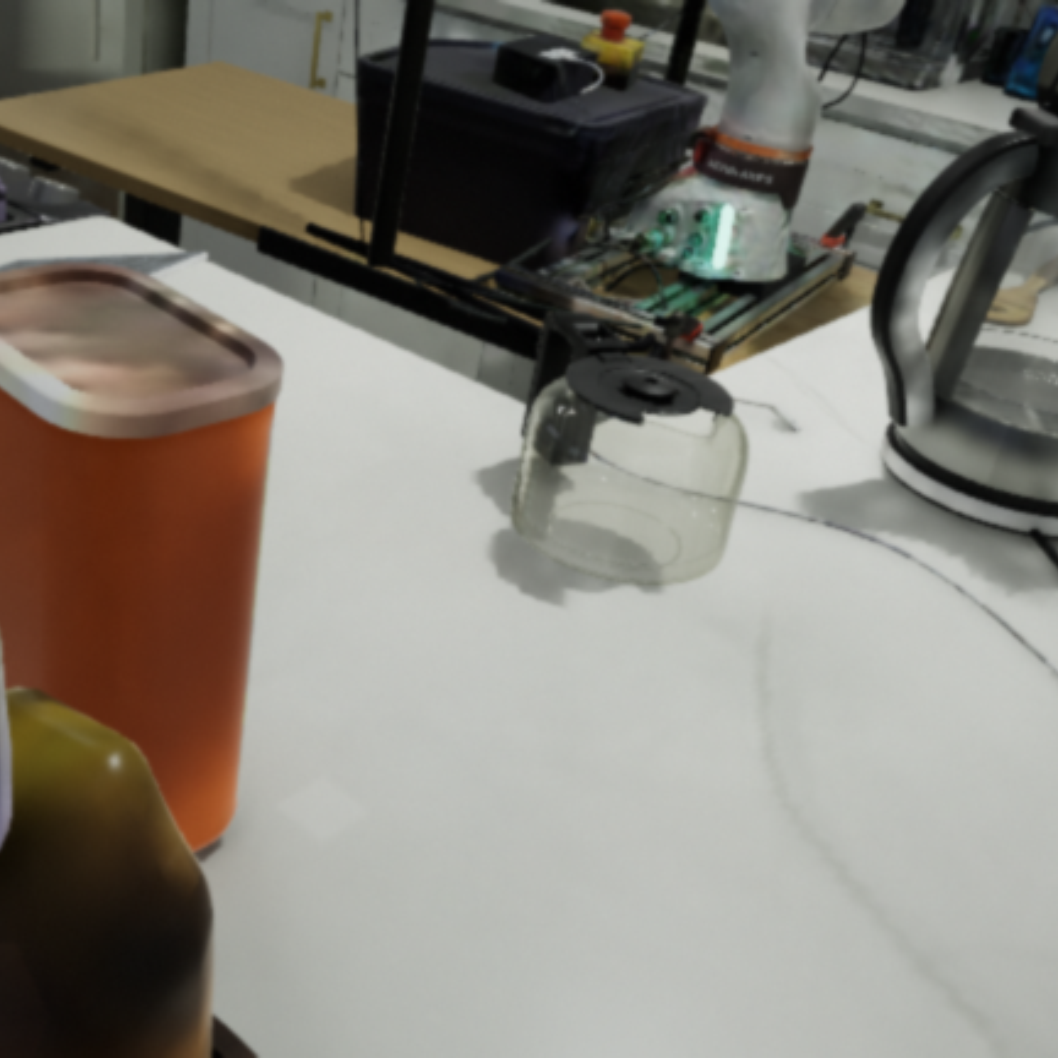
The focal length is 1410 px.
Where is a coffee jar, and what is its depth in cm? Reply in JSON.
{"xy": [613, 500], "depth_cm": 74.8}
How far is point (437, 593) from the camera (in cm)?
75.1
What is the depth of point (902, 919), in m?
0.574
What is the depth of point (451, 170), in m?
1.749
